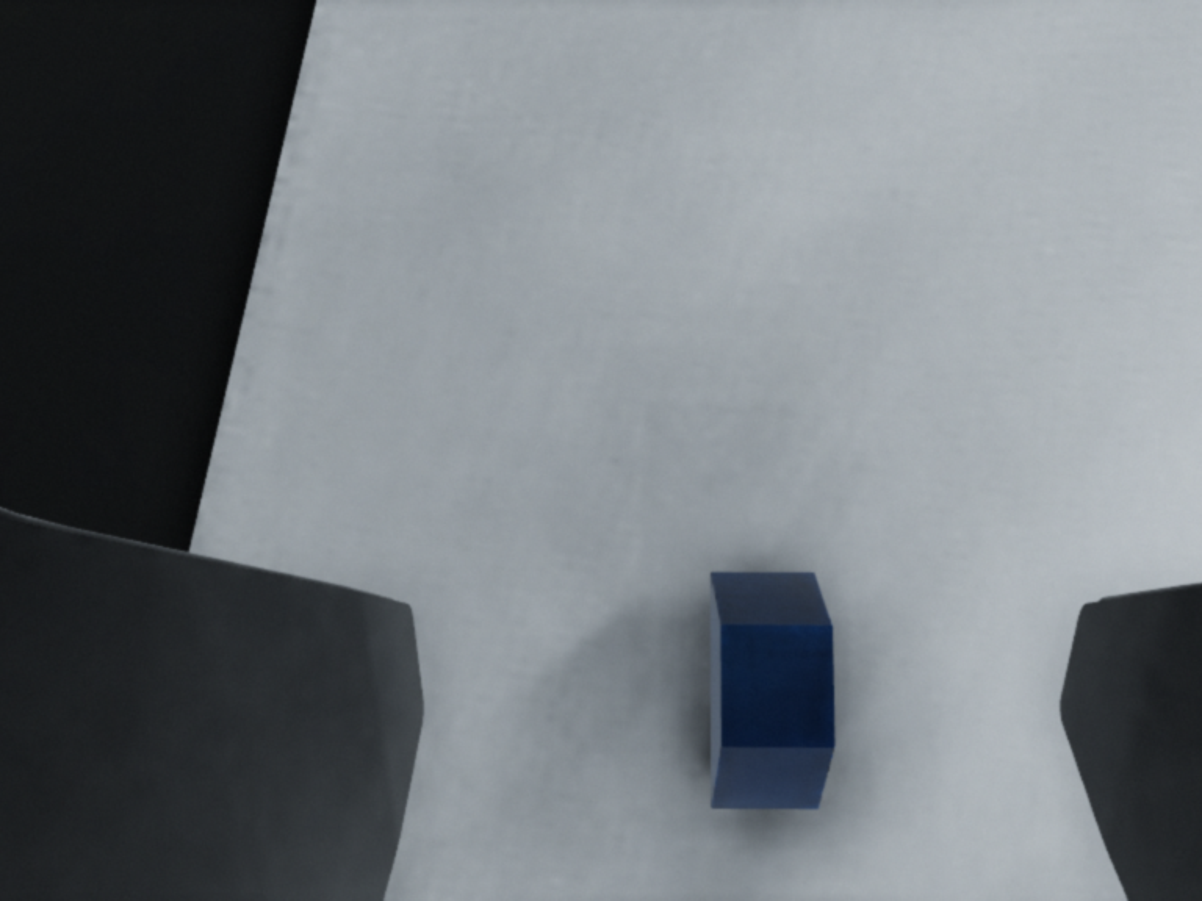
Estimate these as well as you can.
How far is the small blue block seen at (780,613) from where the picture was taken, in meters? 0.114 meters
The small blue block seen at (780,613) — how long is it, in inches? 0.8 inches
